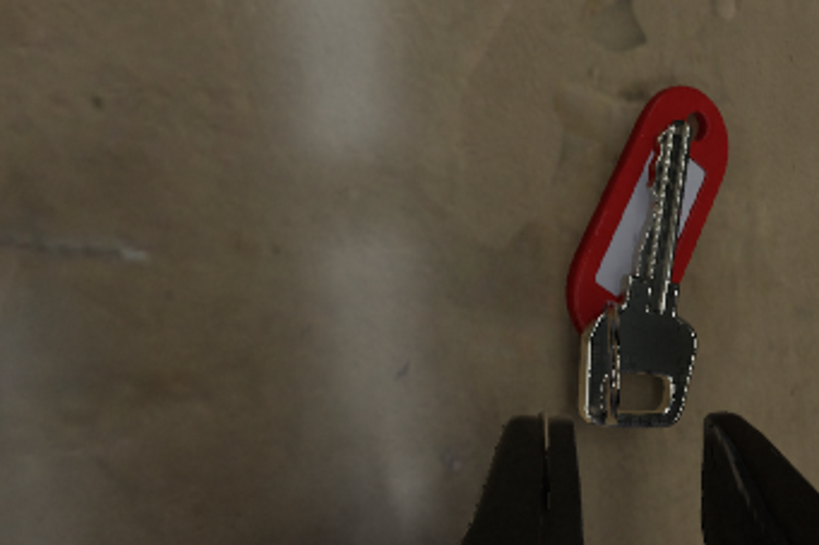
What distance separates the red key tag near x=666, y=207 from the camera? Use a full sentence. From the lens, the red key tag near x=666, y=207 is about 14.3cm away.
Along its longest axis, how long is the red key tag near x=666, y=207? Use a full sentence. In the real world, the longest dimension of the red key tag near x=666, y=207 is about 5.7cm.
